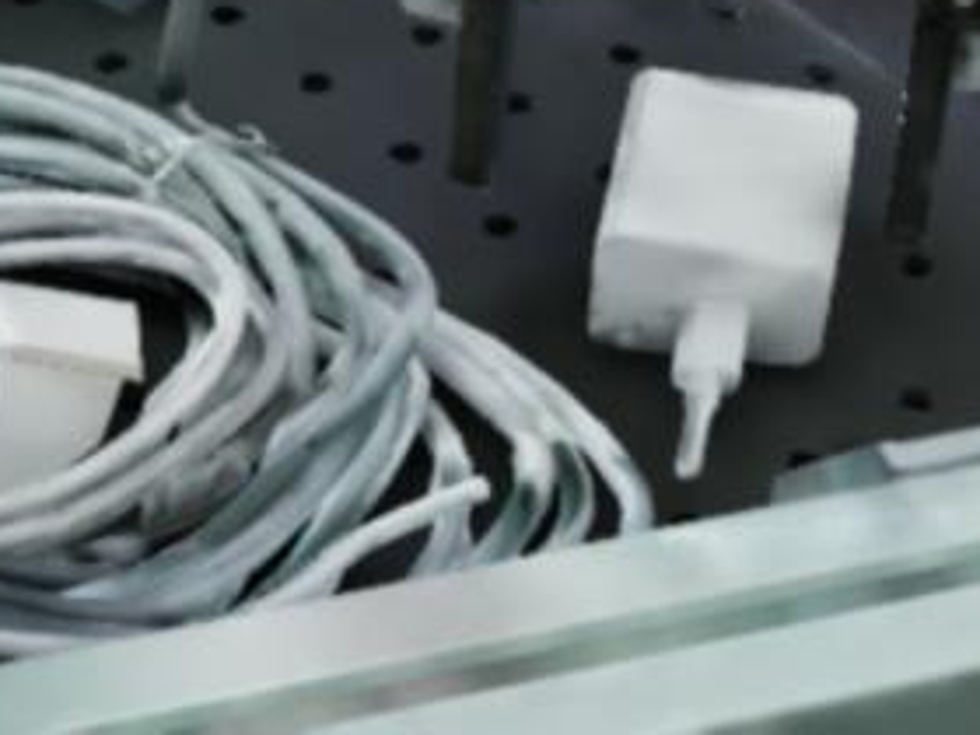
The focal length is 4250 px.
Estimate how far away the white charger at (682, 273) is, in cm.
68.4
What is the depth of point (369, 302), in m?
0.674
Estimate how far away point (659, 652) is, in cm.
59.9
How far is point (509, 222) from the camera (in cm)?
72.5
